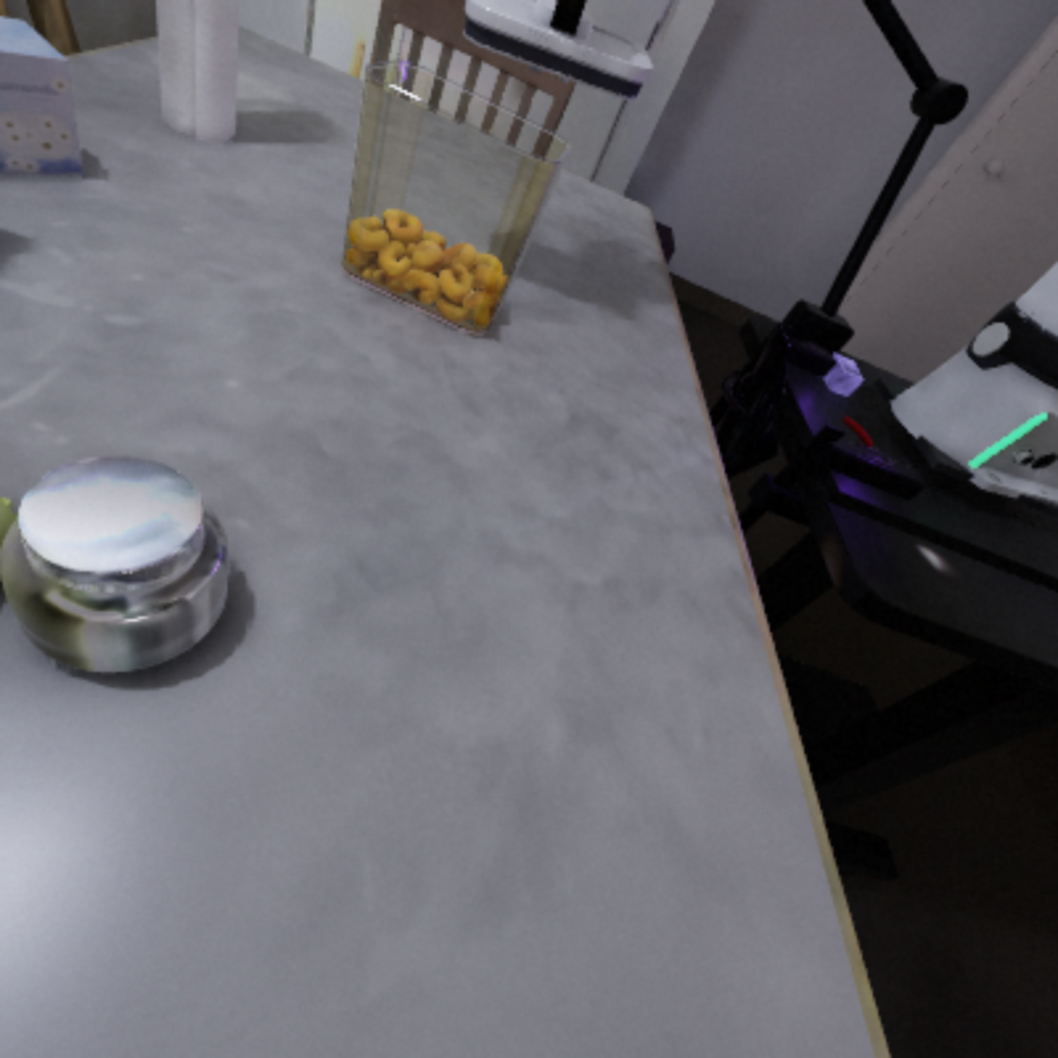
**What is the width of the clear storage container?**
Approximately 150 millimetres.

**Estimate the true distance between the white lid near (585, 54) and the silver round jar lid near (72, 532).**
Approximately 507 millimetres.

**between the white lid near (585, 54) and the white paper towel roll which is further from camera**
The white paper towel roll.

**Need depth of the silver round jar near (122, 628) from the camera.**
Approximately 219 millimetres.

